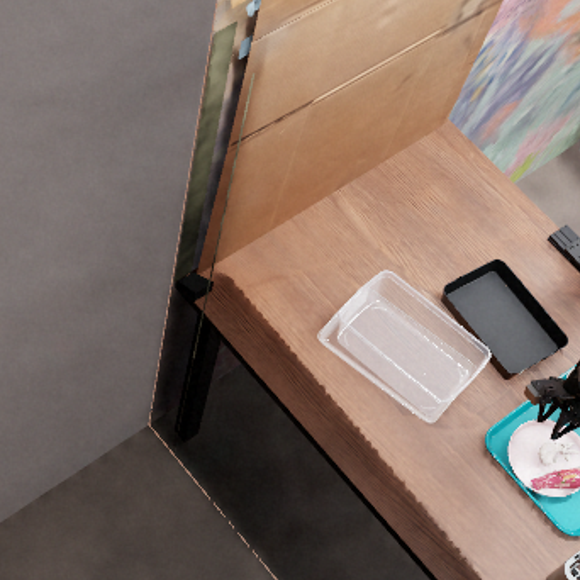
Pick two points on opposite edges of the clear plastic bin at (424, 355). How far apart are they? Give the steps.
Actual size ~ 20.4 cm
Opposite edges: (379, 378), (437, 307)
Size in pixels = sqrt((437 - 379)**2 + (378 - 307)**2) = 92 px
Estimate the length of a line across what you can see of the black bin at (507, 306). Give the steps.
Actual size ~ 26.8 cm
Opposite edges: (467, 273), (539, 362)
Size in pixels = sqrt((539 - 467)**2 + (362 - 273)**2) = 114 px
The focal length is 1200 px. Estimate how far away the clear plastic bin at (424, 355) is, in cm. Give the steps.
Depth = focal length * actual size / size in pixels = 1200 * 20.4 / 92 = 266.1 cm
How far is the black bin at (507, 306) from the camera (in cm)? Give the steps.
Depth = focal length * actual size / size in pixels = 1200 * 26.8 / 114 = 282.1 cm
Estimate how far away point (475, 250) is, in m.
2.897
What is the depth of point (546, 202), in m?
3.963
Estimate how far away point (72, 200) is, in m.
2.173
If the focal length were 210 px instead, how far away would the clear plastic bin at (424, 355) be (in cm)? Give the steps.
Depth = focal length * actual size / size in pixels = 210 * 20.4 / 92 = 46.6 cm
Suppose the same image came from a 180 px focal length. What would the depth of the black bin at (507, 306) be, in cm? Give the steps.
Depth = focal length * actual size / size in pixels = 180 * 26.8 / 114 = 42.3 cm
